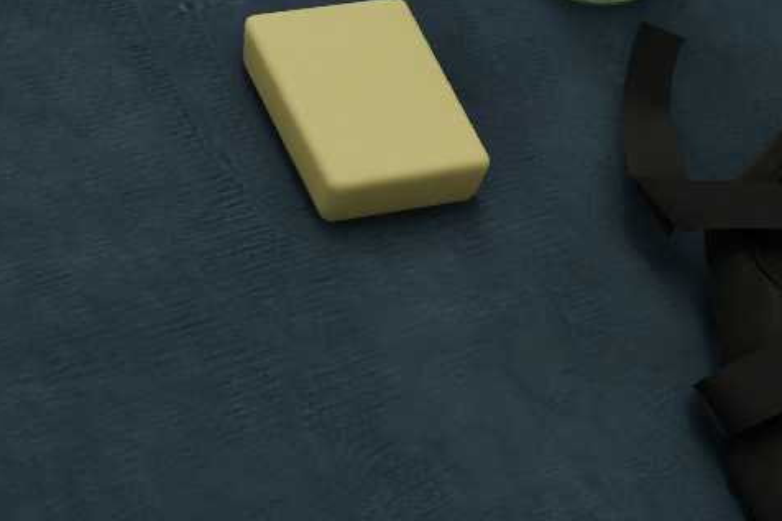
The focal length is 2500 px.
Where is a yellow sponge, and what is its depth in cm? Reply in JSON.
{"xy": [365, 117], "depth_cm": 103.8}
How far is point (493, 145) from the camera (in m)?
1.080
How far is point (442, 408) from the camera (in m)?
0.971
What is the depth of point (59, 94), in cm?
105.0
